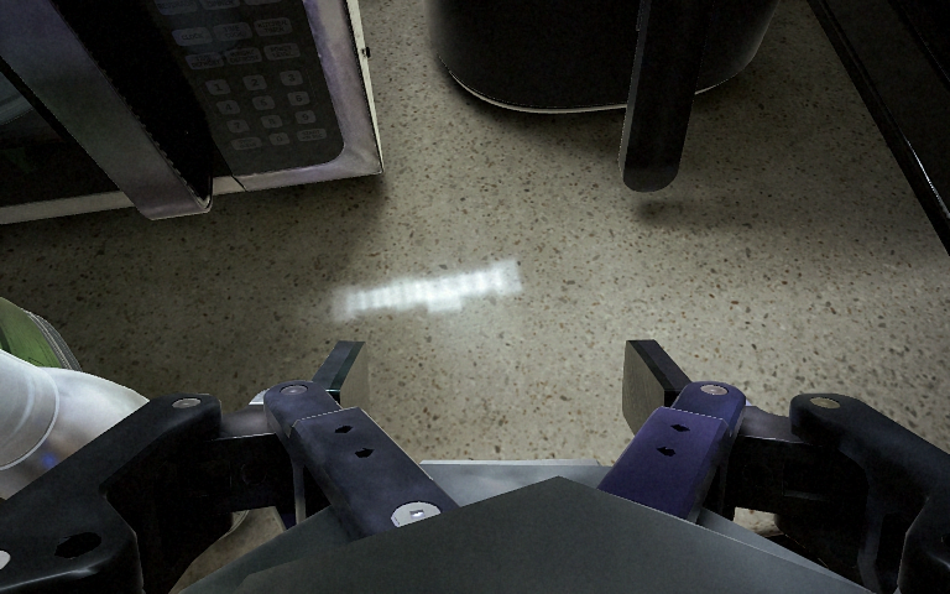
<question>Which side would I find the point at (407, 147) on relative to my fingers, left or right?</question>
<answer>left</answer>
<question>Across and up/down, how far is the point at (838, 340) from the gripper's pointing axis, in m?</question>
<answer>right 0.223 / down 0.056</answer>
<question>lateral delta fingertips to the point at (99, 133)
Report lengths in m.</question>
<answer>left 0.179</answer>
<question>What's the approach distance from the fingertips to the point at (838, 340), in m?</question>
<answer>0.208</answer>
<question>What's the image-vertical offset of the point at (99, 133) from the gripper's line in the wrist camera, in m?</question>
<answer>up 0.068</answer>
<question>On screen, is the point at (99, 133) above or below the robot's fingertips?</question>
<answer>above</answer>
